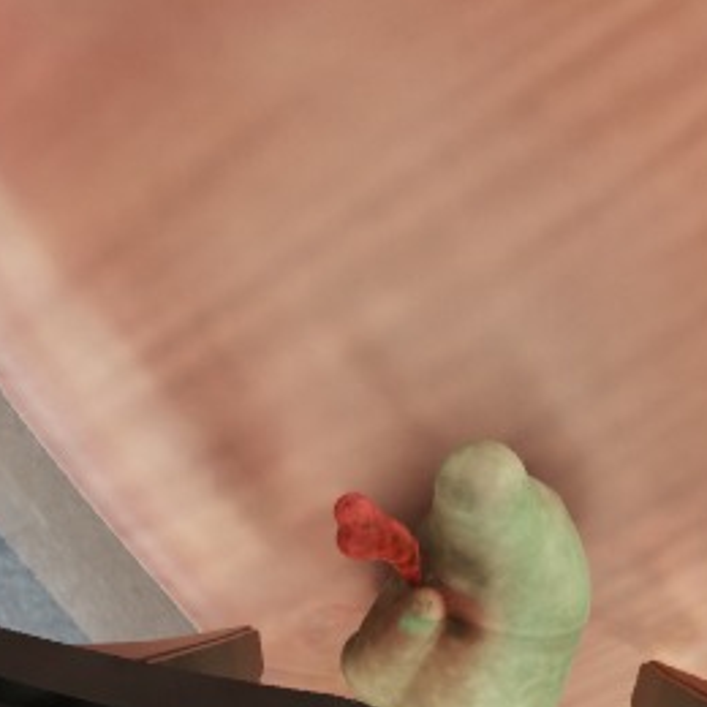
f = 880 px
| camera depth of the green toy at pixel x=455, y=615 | 13.8 cm |
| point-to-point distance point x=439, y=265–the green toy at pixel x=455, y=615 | 5.8 cm |
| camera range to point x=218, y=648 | 13.2 cm |
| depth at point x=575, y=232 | 14.2 cm |
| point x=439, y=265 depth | 14.8 cm |
